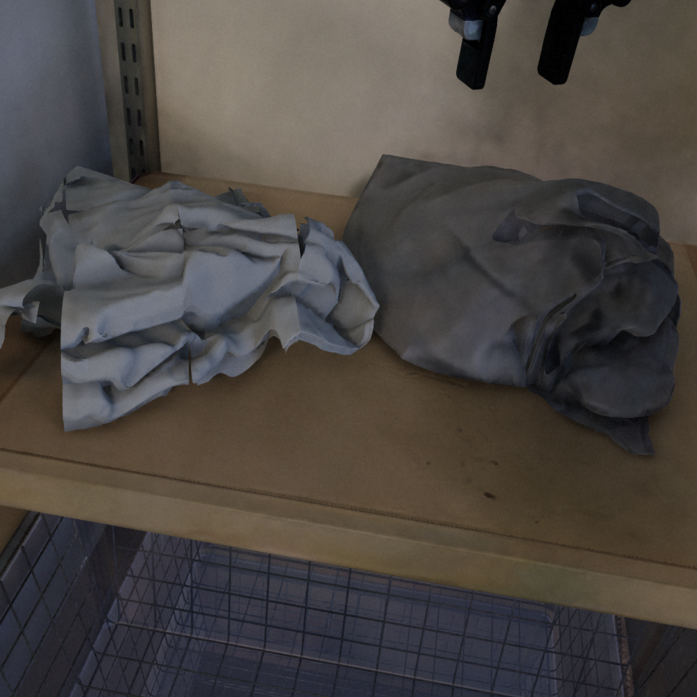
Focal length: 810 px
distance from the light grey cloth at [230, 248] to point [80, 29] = 38.8 cm
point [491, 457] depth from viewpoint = 52.6 cm
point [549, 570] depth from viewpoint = 45.9 cm
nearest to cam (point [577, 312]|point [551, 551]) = point [551, 551]
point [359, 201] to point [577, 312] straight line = 28.1 cm
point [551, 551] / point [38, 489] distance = 30.7 cm
